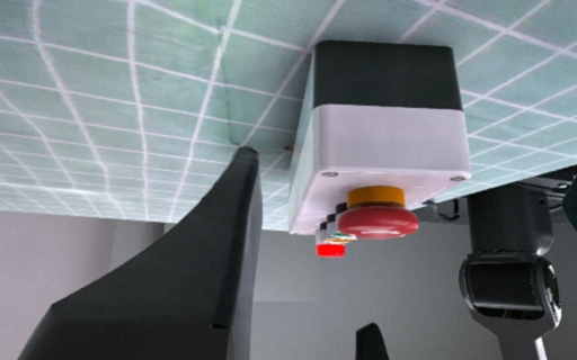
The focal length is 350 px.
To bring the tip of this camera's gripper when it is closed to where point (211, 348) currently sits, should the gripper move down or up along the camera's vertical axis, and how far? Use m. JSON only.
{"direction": "down", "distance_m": 0.018}

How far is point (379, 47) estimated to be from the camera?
15.8cm

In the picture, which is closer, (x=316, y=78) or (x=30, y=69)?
(x=316, y=78)

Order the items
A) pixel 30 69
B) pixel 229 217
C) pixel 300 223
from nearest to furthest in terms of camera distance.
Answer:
1. pixel 229 217
2. pixel 30 69
3. pixel 300 223

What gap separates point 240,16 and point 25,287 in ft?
4.415

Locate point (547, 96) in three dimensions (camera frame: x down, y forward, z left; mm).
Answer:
(-48, 202, -149)

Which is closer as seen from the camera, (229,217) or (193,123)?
(229,217)

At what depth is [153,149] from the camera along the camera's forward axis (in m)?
0.294

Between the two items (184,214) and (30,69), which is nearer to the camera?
(30,69)

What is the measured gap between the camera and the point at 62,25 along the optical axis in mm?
153

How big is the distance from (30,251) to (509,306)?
1313 millimetres

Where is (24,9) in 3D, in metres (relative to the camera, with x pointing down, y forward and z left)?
(-0.070, 0.145, 0.109)

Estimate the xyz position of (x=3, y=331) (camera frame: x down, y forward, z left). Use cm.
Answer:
(43.1, 100.2, 80.9)

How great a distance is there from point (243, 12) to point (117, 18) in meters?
0.054

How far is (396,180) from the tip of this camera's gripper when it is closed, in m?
0.042

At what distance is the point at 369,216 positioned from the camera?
15.2 centimetres

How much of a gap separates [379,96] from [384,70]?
14 mm

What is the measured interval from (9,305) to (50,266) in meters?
0.366

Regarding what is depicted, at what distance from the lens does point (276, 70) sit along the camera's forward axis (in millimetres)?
183

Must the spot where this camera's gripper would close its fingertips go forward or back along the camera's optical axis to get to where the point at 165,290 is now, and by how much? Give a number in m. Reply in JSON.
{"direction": "back", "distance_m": 0.065}

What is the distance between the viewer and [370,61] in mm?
155

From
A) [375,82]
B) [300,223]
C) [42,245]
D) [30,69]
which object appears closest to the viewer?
[375,82]

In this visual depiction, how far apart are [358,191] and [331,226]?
0.064 m

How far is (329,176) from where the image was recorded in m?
0.148

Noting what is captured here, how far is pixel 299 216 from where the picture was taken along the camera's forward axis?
23.5cm

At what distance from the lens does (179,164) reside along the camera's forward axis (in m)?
0.332

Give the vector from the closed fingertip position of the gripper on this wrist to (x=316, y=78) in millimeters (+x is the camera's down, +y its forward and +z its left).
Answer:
(-43, 45, 29)
